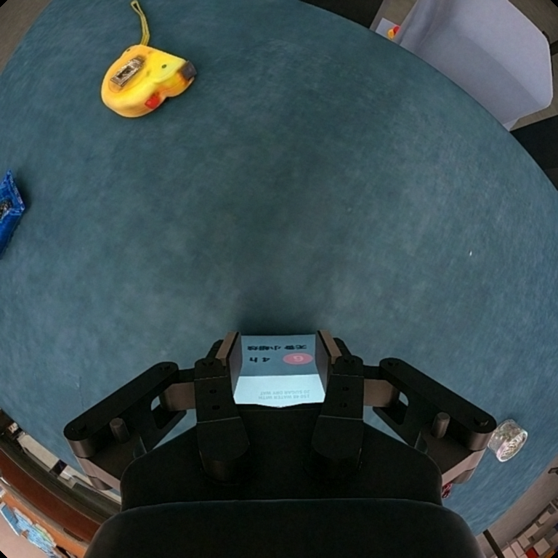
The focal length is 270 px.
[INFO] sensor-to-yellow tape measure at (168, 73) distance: 6.2 in.
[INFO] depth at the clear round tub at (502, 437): 9.6 in.
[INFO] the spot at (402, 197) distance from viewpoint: 8.3 in.
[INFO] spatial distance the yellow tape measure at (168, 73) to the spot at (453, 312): 13.3 in.
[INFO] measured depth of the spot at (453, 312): 9.1 in.
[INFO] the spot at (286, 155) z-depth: 8.1 in.
